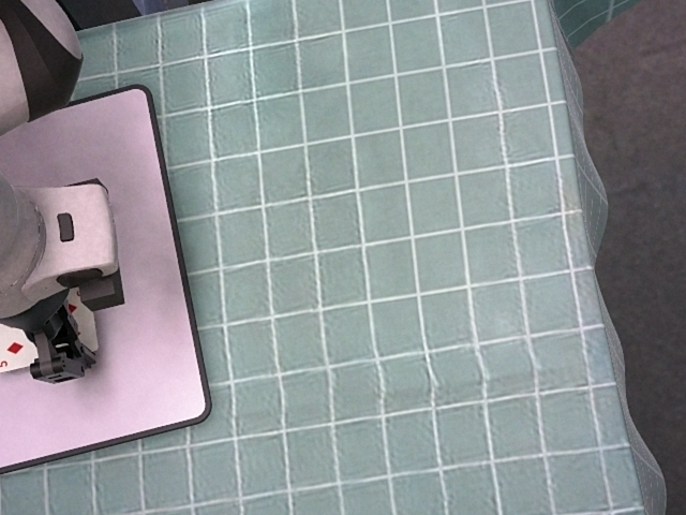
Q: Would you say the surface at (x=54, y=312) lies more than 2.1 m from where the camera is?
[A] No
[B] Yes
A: [A] No
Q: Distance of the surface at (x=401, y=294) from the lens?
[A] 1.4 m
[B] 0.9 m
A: [A] 1.4 m
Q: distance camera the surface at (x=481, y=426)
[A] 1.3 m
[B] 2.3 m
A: [A] 1.3 m
